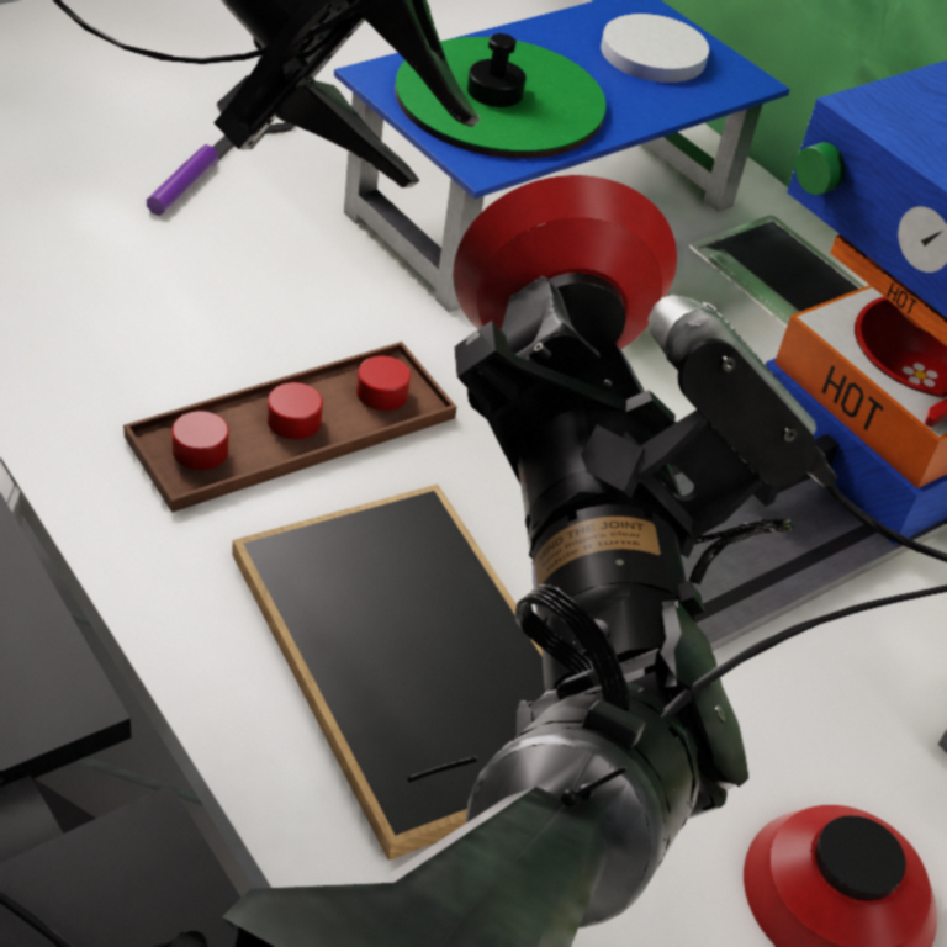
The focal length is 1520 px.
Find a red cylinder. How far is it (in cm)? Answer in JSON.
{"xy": [291, 408], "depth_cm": 99.4}
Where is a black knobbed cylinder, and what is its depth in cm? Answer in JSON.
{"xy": [497, 84], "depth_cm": 108.9}
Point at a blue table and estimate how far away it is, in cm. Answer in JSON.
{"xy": [703, 81], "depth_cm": 117.4}
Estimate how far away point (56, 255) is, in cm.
111.8
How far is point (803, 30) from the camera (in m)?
1.250
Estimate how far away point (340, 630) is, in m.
0.882
